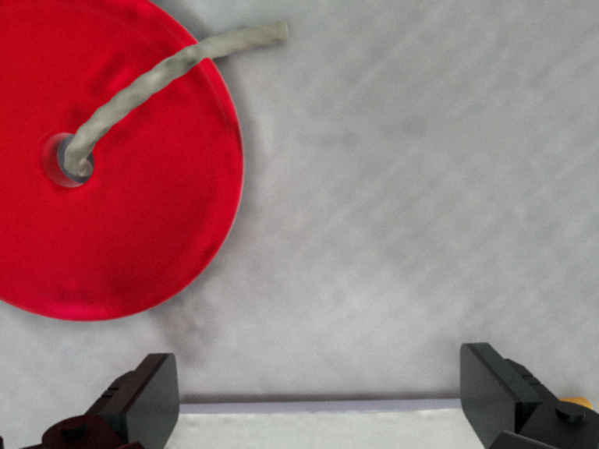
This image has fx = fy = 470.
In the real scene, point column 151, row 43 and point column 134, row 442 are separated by 9.6 cm, point to point.
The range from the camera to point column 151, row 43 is 12.3 cm.
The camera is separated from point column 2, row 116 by 12.8 cm.
